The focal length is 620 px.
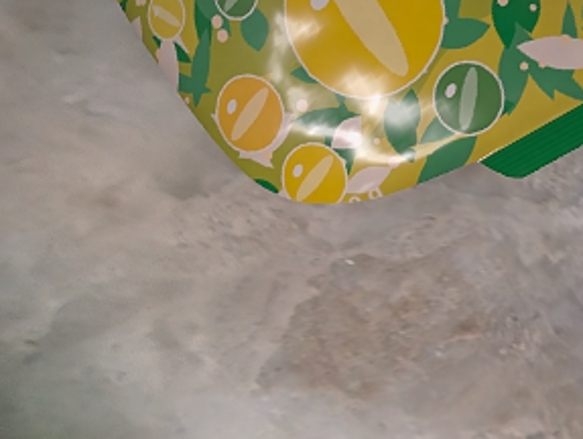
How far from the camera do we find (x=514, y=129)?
0.537 feet

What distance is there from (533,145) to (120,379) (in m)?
0.130

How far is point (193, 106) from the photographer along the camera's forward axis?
0.178m

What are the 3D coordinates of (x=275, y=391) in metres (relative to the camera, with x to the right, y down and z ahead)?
(-0.004, 0.047, 0.168)

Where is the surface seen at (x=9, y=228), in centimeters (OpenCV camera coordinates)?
(-7.9, 0.3, 18.2)

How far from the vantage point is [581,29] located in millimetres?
156

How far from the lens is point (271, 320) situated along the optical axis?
0.170 metres

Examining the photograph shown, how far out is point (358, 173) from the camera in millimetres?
167

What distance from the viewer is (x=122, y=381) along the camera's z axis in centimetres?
17.3

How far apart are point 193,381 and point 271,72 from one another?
86mm

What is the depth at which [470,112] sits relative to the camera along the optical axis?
0.161 meters

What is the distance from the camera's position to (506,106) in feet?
0.528

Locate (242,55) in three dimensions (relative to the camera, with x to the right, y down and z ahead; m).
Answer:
(-0.013, -0.044, 0.167)

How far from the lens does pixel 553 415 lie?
0.158 meters

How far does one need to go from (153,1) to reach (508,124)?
10.4cm
